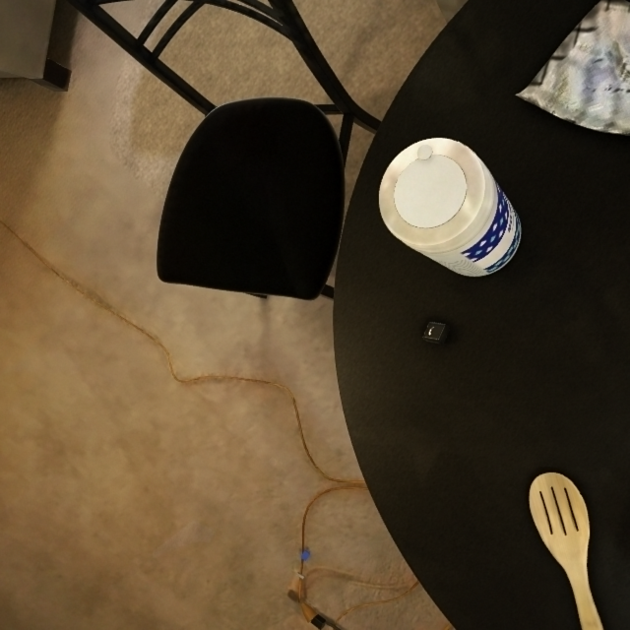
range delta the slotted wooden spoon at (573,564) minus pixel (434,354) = -0.10 m
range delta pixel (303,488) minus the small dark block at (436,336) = 0.95 m
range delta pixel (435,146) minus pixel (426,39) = -1.04 m
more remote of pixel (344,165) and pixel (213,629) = pixel (213,629)
